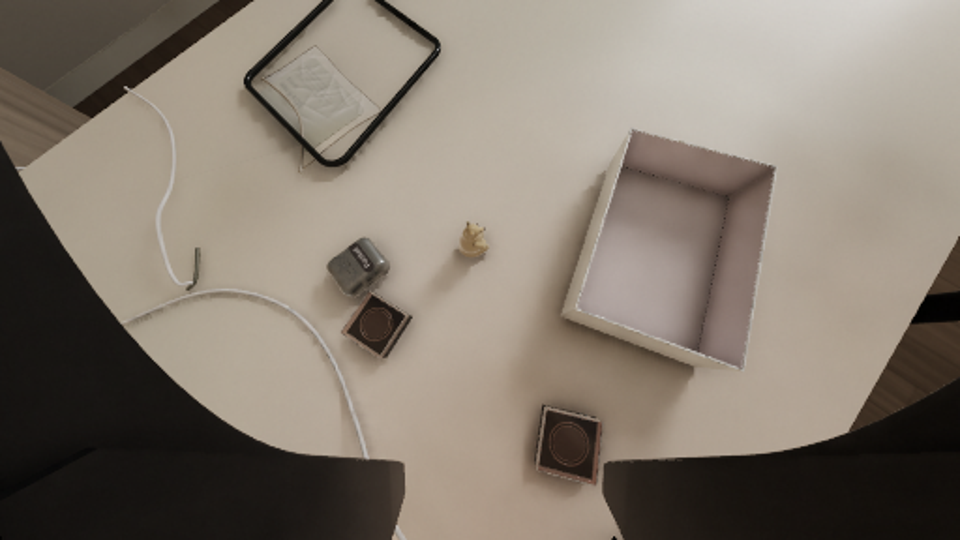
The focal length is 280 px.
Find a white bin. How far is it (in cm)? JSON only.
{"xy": [694, 210], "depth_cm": 26.3}
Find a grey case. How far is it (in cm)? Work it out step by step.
Pixel: (370, 259)
Edge pixels: (337, 282), (380, 250)
Apparent size = √((380 − 337)² + (282 − 250)²) = 54 px
Physical size ≈ 4.6 cm
Distance = focal length × physical size / apparent size = 280 × 4.6 / 54 = 23.9 cm
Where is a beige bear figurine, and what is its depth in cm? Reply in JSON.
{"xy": [475, 233], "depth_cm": 22.9}
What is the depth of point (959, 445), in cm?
2.6
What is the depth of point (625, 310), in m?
0.243
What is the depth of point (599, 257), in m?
0.256
